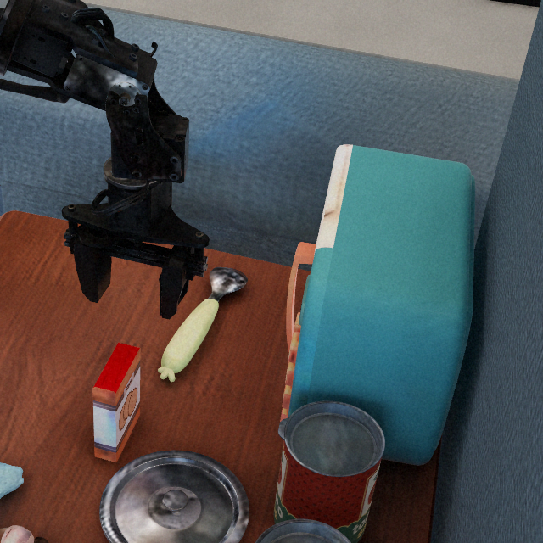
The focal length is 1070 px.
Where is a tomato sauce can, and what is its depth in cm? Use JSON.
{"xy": [321, 489], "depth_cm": 66.8}
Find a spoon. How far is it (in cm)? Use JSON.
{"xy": [185, 343], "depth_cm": 83.2}
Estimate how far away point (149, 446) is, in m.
0.771
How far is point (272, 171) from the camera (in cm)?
98.3
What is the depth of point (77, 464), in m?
0.753
